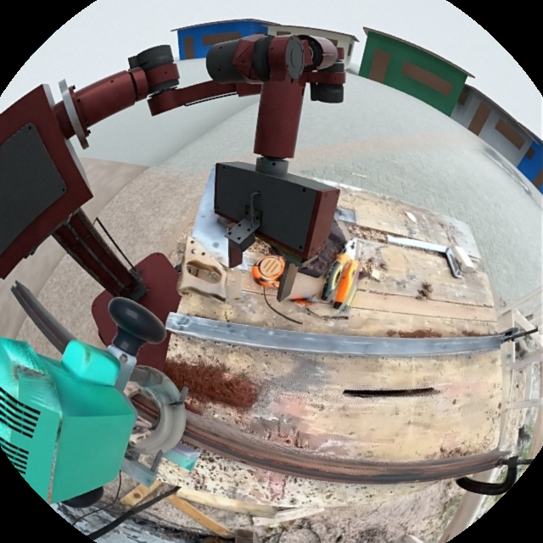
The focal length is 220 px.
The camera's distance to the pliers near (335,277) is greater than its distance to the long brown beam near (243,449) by twenty centimetres.
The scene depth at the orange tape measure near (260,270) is forty-five centimetres.
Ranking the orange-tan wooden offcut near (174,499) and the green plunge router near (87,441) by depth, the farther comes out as the orange-tan wooden offcut.
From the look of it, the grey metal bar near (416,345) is thirty-nine centimetres from the camera.
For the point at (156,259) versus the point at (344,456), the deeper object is the point at (156,259).
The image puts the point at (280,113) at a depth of eighteen centimetres.
